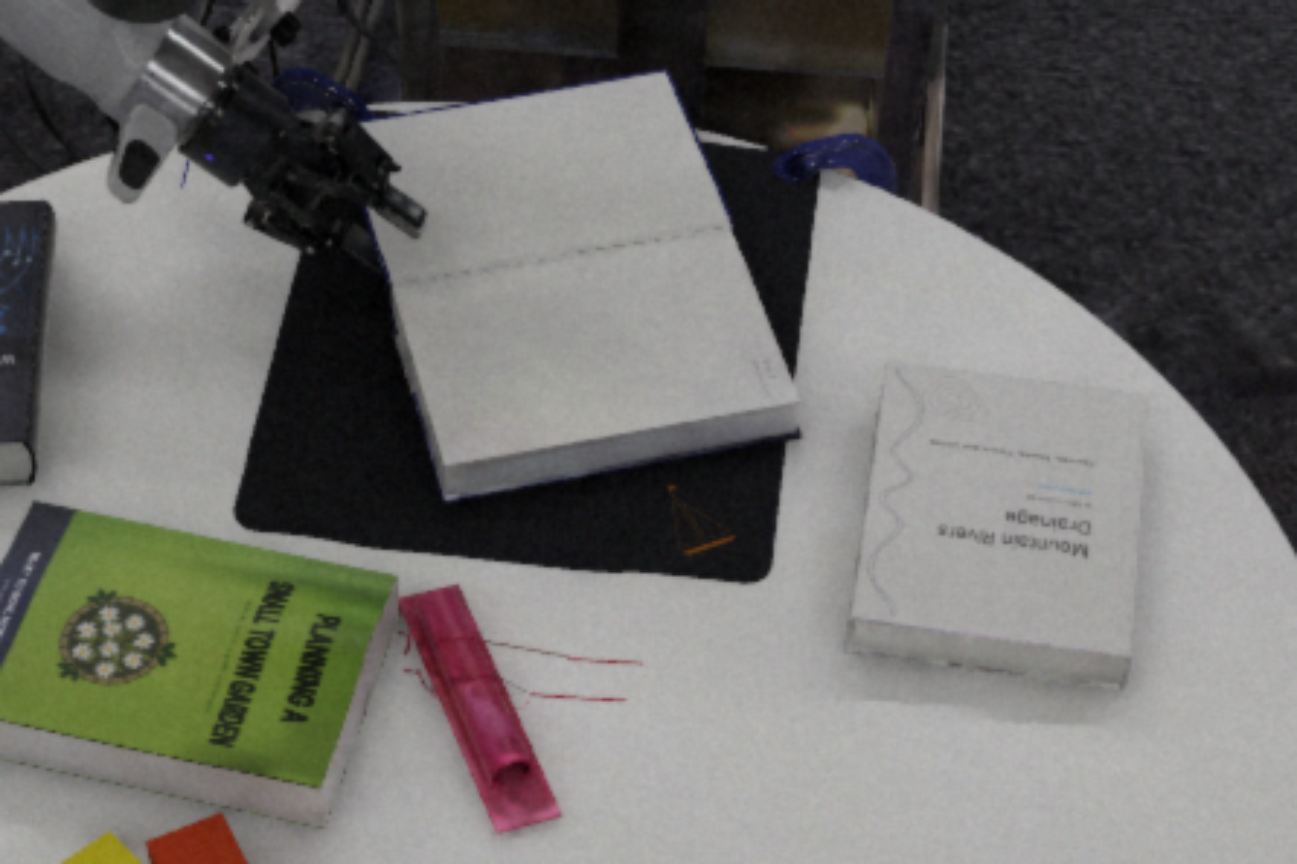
> How broad is the white book at column 984, row 469 (metres)?
Close to 0.19 m.
> Give me the range from the camera to the open book at column 588, row 312. Use metres.
Its depth is about 1.95 m.
> Taking depth into account, what's the distance between the open book at column 588, row 312 and the black mat at column 312, row 466 (metres)?
It's about 0.23 m.
